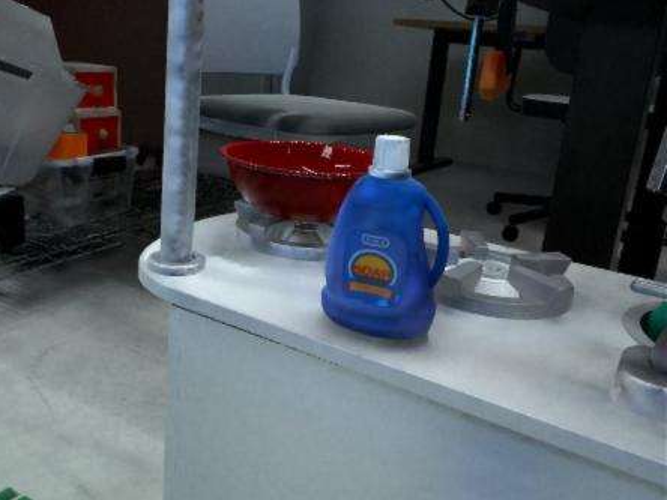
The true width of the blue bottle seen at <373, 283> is 7.2 cm.
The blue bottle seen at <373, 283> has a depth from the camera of 39.5 cm.
